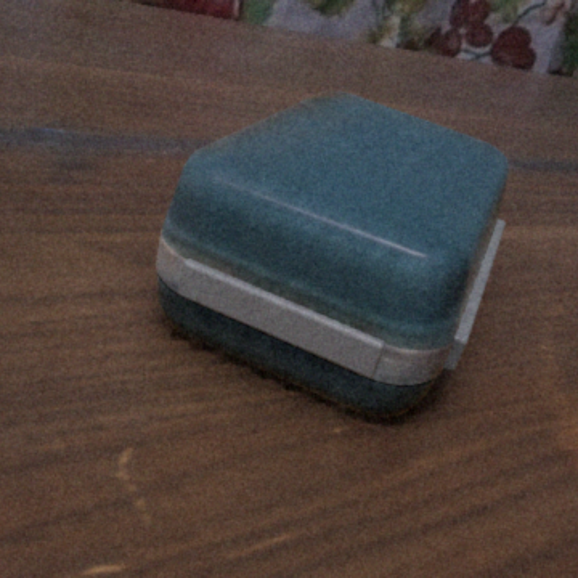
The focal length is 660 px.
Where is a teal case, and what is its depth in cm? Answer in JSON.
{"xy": [347, 307], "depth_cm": 14.8}
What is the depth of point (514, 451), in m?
0.17
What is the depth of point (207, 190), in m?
0.15
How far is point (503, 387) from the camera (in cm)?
19.2
